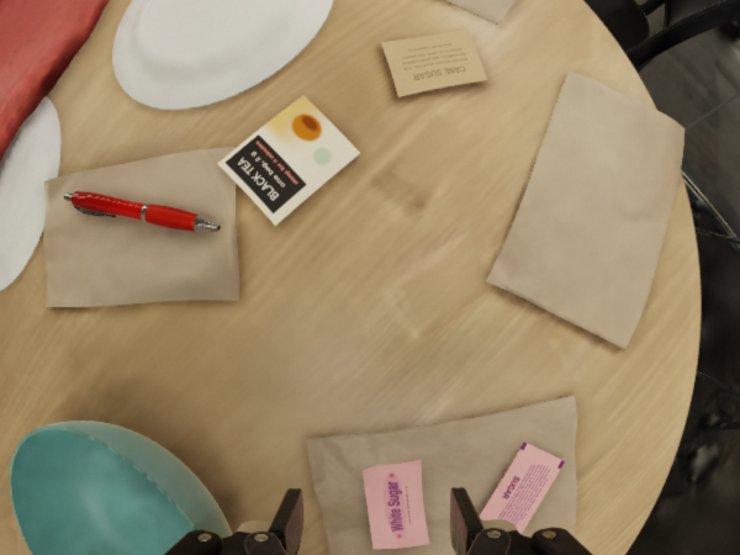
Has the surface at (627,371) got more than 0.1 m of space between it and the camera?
yes
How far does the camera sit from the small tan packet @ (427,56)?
approx. 0.225 m
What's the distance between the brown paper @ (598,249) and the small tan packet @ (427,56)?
approx. 0.164 m
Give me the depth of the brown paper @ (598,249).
approx. 0.216 m
